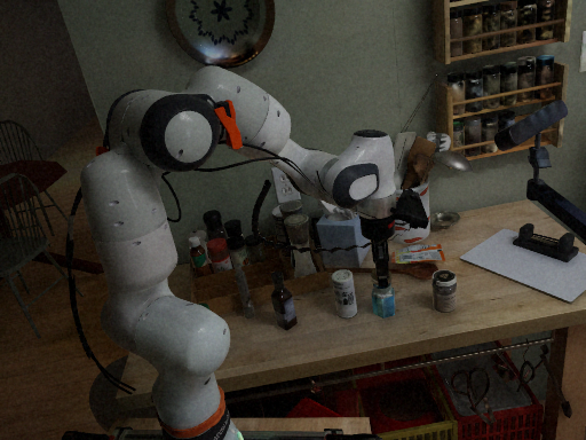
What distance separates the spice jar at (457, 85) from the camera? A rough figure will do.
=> Estimated at 132 centimetres.
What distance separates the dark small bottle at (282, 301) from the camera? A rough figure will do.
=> Estimated at 116 centimetres.
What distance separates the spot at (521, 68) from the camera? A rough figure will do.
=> Estimated at 133 centimetres.
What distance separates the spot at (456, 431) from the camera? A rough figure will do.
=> Estimated at 133 centimetres.
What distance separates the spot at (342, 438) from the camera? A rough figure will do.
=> Estimated at 95 centimetres.
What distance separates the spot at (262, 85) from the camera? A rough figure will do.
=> Estimated at 135 centimetres.
